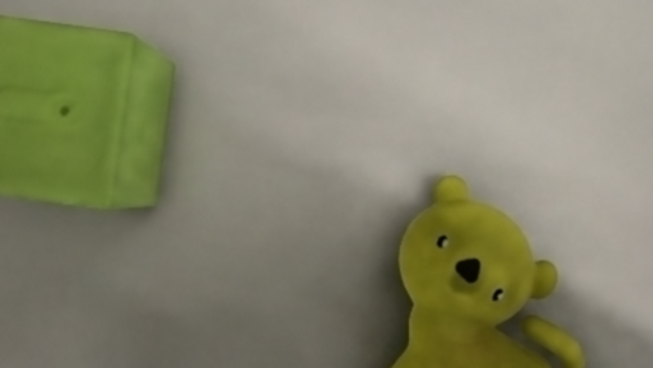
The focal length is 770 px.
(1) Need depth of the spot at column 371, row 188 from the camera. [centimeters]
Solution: 28.5 cm
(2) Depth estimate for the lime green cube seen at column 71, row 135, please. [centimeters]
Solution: 23.6 cm
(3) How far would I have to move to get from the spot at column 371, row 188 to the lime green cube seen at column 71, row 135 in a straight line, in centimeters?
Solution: 10.8 cm
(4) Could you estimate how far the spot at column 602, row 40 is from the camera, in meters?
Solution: 0.283 m
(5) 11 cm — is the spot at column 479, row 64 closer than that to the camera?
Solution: no
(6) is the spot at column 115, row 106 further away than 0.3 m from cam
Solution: no
